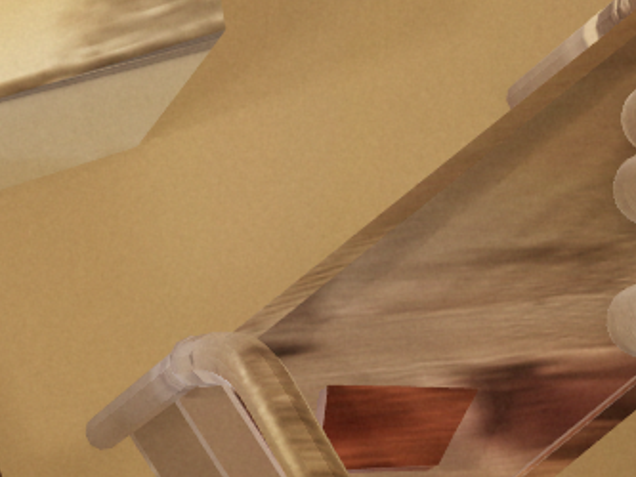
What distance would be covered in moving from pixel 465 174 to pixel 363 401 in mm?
212

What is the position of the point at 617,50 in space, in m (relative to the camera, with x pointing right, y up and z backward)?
(0.231, 0.145, -3.113)

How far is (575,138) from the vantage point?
122.01 inches

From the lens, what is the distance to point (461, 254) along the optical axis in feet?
10.083

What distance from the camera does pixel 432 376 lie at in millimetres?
3058

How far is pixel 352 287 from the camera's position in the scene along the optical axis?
3057 mm

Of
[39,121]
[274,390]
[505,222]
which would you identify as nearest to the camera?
[274,390]

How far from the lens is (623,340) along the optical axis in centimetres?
304.5

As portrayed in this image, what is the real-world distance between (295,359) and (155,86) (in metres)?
0.412

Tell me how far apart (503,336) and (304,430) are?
0.832 ft

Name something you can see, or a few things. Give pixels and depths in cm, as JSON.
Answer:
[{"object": "reddish-brown box", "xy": [396, 411], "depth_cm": 298.4}]

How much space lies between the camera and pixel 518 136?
309.2cm

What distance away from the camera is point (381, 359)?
120.20 inches

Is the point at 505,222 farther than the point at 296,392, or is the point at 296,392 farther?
the point at 505,222

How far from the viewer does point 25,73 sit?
123.50 inches

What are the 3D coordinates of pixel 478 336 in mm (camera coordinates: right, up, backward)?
(122, -75, -3067)

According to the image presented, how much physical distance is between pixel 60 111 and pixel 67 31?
19.0cm

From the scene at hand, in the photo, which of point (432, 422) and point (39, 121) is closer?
point (432, 422)
